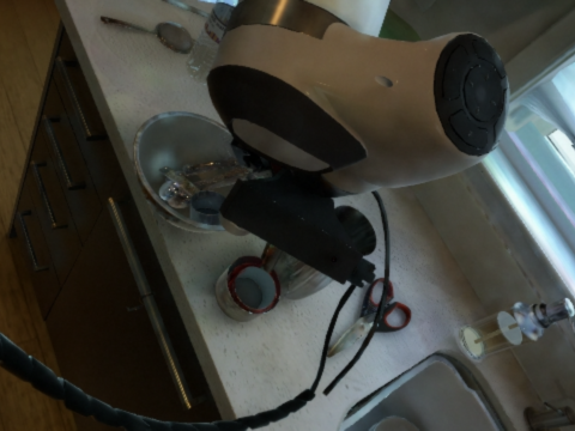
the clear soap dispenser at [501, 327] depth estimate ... 816 mm
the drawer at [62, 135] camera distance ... 914 mm
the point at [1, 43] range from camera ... 1737 mm
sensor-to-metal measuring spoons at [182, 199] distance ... 653 mm
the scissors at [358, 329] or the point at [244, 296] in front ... The point at [244, 296]
